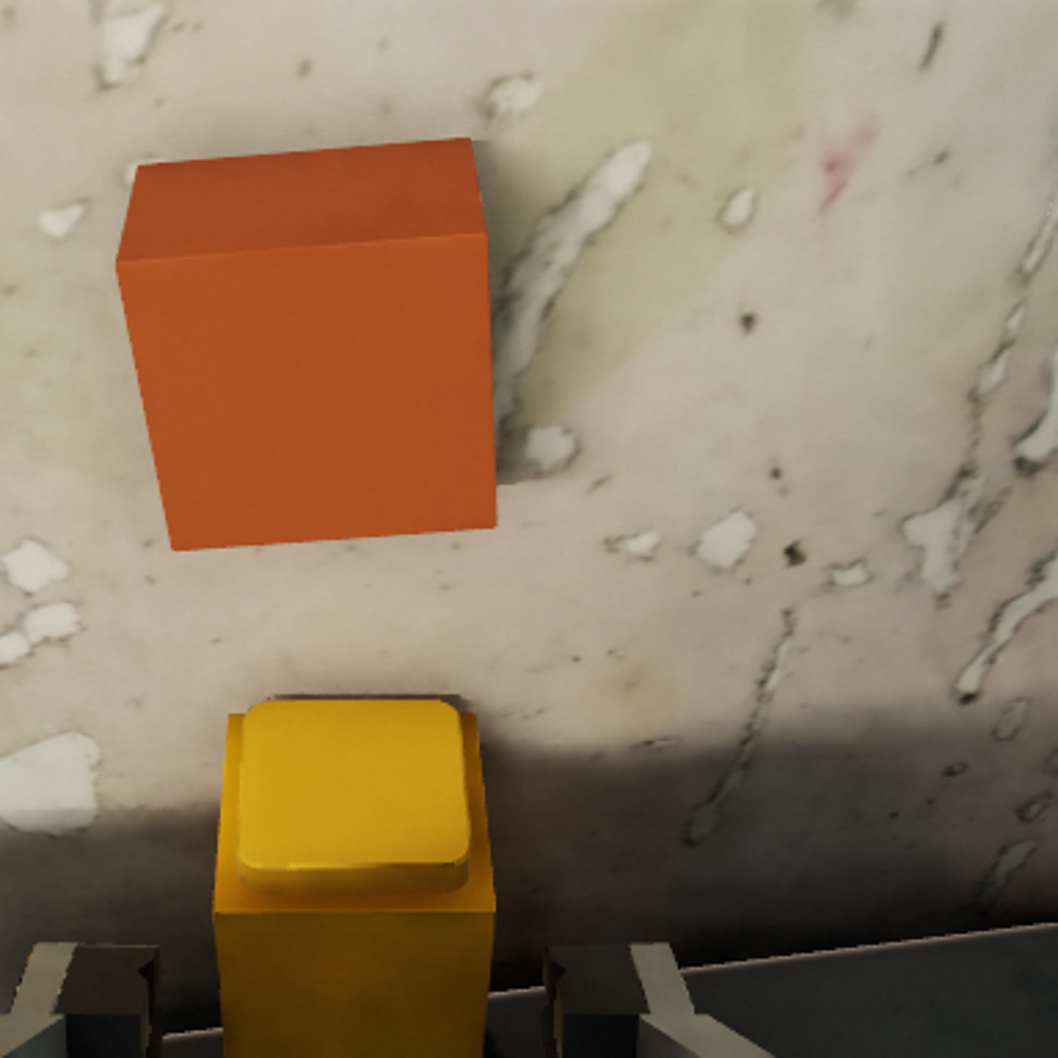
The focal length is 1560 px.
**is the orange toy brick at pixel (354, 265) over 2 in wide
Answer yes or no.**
no

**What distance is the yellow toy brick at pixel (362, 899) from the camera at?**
Roughly 17.5 cm.

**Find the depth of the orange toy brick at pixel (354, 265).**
I'd estimate 13.2 cm.

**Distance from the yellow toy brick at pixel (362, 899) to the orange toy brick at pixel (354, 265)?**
7.7 cm or so.

